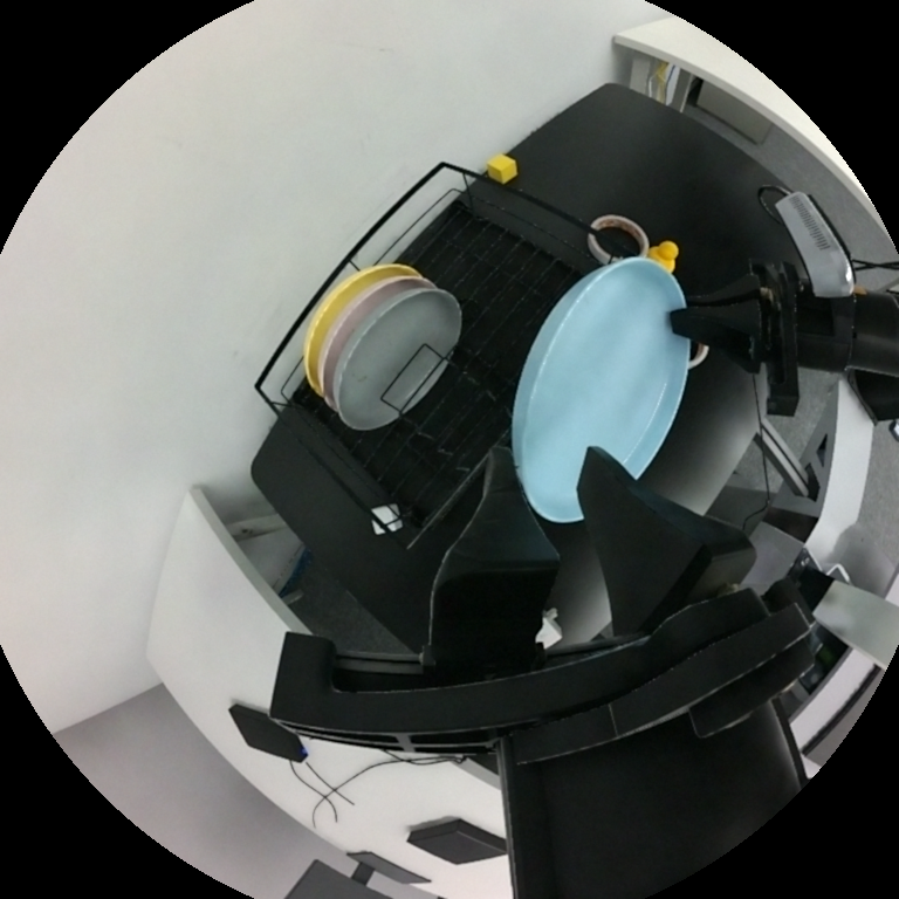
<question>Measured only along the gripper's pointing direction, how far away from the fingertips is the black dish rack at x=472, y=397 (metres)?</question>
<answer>0.306</answer>
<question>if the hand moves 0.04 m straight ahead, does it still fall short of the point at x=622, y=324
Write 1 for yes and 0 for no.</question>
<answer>1</answer>
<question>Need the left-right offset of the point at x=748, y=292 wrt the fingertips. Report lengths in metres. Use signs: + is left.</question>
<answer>-0.164</answer>
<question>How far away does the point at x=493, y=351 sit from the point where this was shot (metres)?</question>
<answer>0.433</answer>
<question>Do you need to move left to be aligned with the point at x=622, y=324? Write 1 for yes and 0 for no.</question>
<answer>0</answer>
